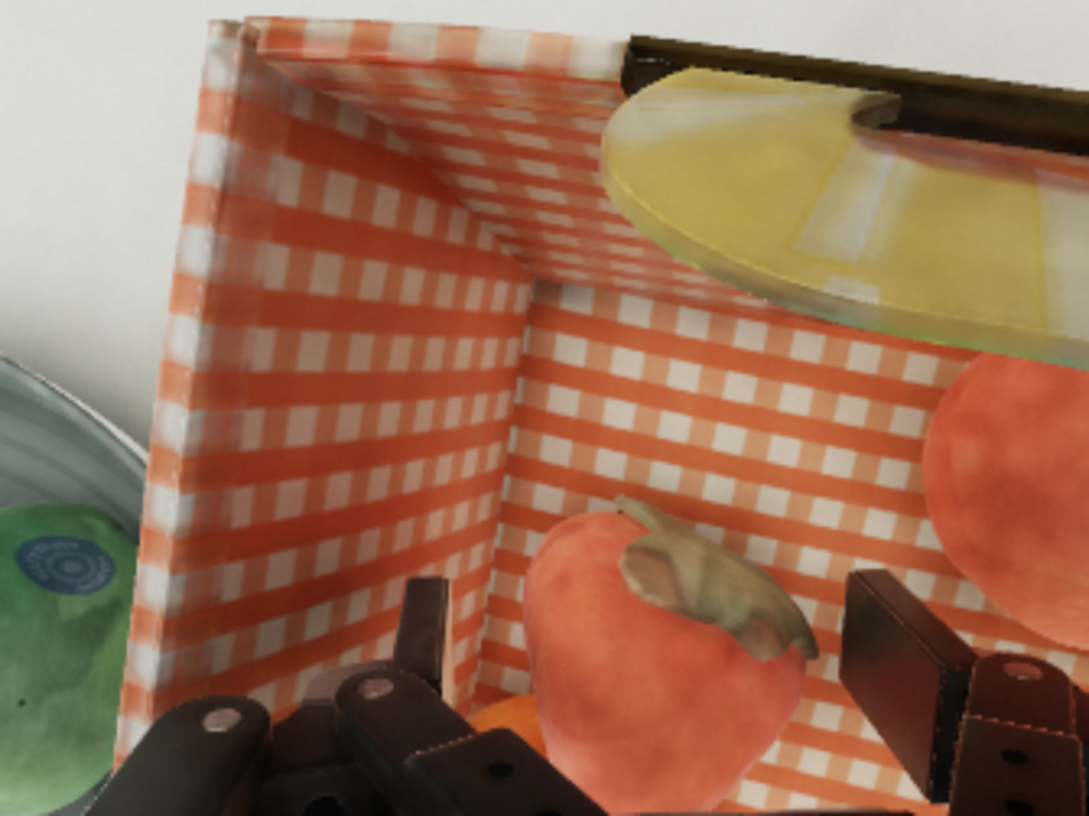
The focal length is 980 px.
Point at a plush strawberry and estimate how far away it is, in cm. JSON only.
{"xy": [671, 687], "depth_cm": 14.8}
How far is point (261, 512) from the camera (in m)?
0.136
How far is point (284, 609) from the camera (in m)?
0.146
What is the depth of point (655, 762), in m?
0.146
